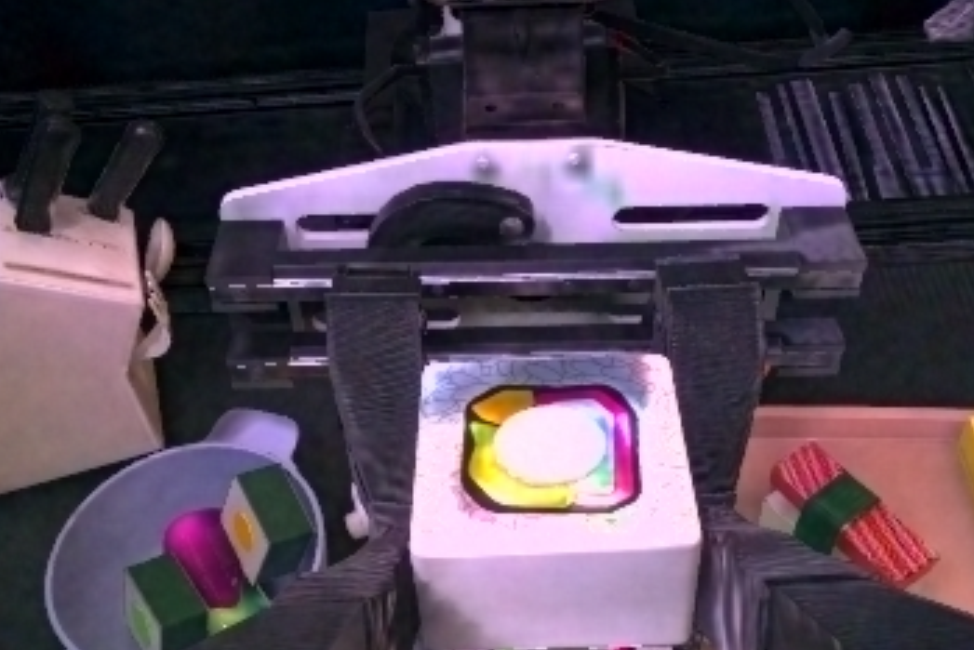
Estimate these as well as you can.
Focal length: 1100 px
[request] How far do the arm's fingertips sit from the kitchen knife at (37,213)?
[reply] 401 mm away.
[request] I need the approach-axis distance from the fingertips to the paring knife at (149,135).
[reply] 362 mm along the approach axis.
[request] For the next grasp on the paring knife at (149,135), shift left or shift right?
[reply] Going by the photo, left.
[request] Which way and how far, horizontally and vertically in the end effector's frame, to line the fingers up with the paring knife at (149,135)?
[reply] The gripper should go 168 mm to the left and 49 mm down.
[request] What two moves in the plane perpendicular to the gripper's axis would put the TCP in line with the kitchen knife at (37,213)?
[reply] To center the kitchen knife at (37,213) on the tool axis, the gripper moves 213 mm to the left and 75 mm down.
